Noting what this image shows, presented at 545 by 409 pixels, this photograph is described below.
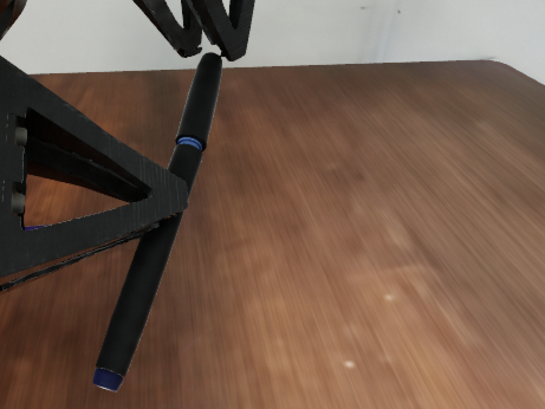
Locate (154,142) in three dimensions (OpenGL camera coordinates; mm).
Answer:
(-109, 57, -377)

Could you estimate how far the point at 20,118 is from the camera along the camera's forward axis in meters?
0.117

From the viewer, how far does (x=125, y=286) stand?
0.147 meters

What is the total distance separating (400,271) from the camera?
11.55 inches

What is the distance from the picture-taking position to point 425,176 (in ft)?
1.246

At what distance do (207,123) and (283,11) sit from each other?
70.2 centimetres

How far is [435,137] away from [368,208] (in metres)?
0.138

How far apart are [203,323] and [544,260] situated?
0.221 metres

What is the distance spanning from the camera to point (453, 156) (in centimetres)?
40.9

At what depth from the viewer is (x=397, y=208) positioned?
13.49 inches

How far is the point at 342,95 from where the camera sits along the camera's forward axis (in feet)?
1.602

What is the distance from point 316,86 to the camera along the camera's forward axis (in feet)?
1.640

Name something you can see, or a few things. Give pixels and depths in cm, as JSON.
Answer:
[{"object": "black pen cap", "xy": [202, 117], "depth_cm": 18.5}, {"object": "black pen barrel", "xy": [147, 265], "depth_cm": 15.0}]

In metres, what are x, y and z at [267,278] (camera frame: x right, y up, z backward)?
(-0.007, -0.043, -0.273)
